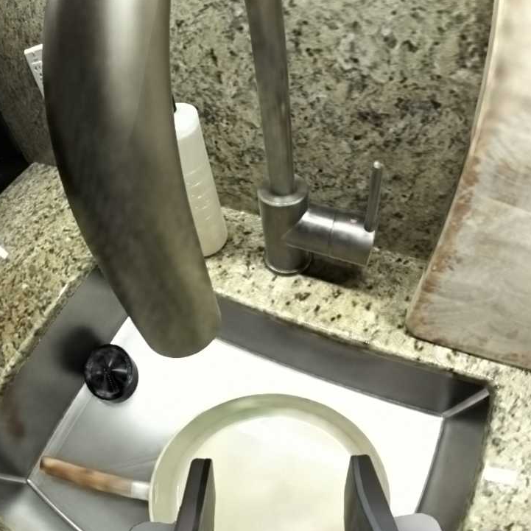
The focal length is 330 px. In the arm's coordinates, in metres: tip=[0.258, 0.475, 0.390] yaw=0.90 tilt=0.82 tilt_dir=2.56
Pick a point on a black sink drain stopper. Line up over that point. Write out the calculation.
Black sink drain stopper: at (124, 389)
Where the gripper would land: (293, 473)
Offset right in the image ~ -0.241 m
Offset up in the image ~ 0.109 m
Image right, in the arm's axes = (cos(yaw), sin(yaw)) = (cos(0.90), sin(0.90)) = (0.622, 0.783)
Image up, in the arm's axes = (-sin(yaw), cos(yaw)) = (-0.783, 0.622)
Move = offset right * image right + offset up * image up = -0.241 * (0.622, 0.783) + 0.109 * (-0.783, 0.622) = (-0.235, -0.121) m
Goal = tip + move = (0.258, 0.475) + (-0.235, -0.121) = (0.023, 0.354) m
Distance to move = sqrt((-0.235)**2 + (-0.121)**2) = 0.264 m
Lined up to begin with (within 0.02 m)? 0.264 >= 0.02, so no
